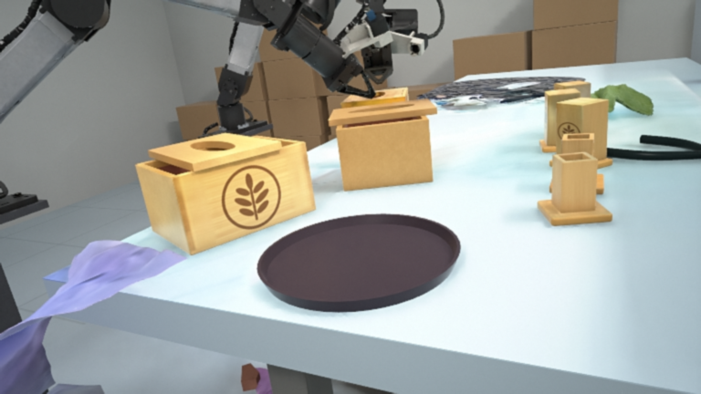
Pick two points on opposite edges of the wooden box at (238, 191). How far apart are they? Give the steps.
Real size ≈ 19.2 cm
Edge pixels: (147, 213), (310, 175)
Size in pixels = √((310 - 147)² + (213 - 175)²) = 167 px
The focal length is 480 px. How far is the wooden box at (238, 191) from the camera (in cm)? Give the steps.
Distance = focal length × real size / size in pixels = 480 × 19.2 / 167 = 55.2 cm
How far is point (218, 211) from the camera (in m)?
0.51
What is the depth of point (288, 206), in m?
0.56
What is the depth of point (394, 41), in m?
1.06
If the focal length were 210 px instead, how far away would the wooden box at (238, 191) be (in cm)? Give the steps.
Distance = focal length × real size / size in pixels = 210 × 19.2 / 167 = 24.1 cm
